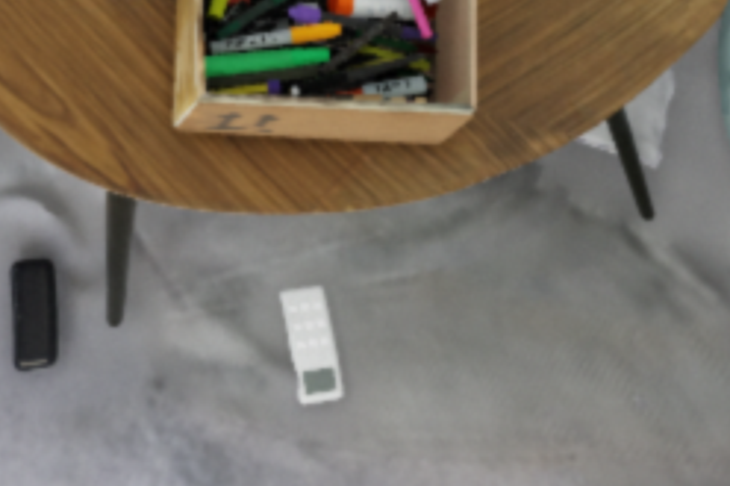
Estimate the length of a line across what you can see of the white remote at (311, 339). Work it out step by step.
Physical size: about 13.1 cm
Edges: (302, 289), (322, 400)
Apparent size = sqrt((322 - 302)^2 + (400 - 289)^2) = 113 px
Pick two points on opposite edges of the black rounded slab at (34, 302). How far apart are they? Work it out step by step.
Physical size: about 12.2 cm
Edges: (33, 259), (37, 370)
Apparent size = sqrt((37 - 33)^2 + (370 - 259)^2) = 111 px
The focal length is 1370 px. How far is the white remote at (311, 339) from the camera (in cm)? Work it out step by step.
Distance = focal length * physical size / apparent size = 1370 * 13.1 / 113 = 158.8 cm
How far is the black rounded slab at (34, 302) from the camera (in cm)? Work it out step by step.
Distance = focal length * physical size / apparent size = 1370 * 12.2 / 111 = 150.6 cm
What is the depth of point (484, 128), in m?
1.209
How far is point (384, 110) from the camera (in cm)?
109.6
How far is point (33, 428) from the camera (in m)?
1.524
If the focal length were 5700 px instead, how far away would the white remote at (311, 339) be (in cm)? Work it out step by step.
Distance = focal length * physical size / apparent size = 5700 * 13.1 / 113 = 660.8 cm
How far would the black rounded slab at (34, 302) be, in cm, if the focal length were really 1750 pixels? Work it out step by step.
Distance = focal length * physical size / apparent size = 1750 * 12.2 / 111 = 192.3 cm
